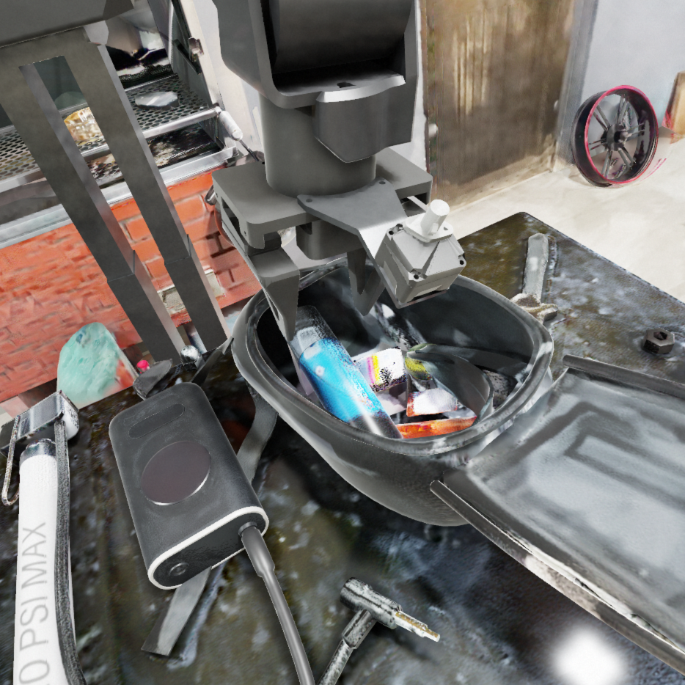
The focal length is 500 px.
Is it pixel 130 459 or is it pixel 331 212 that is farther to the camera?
pixel 130 459

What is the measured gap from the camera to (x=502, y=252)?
0.520m

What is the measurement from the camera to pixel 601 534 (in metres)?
0.222

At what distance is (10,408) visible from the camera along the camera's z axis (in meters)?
1.360

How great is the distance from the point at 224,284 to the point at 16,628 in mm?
1228

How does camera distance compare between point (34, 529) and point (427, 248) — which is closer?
point (427, 248)

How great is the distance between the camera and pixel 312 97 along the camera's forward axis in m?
0.204

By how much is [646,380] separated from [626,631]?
123mm

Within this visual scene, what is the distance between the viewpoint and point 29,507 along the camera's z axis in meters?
0.334

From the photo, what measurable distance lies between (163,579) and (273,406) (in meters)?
0.134

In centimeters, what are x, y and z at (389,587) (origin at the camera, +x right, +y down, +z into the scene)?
(2.9, 15.1, 30.6)

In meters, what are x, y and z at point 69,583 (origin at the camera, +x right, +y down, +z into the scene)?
(-0.174, 0.153, 0.311)

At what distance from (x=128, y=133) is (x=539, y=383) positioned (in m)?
0.624

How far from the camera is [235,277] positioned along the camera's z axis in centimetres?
145.3

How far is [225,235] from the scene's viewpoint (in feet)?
3.903

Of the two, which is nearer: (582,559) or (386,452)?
(582,559)

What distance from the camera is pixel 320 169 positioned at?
0.229 meters
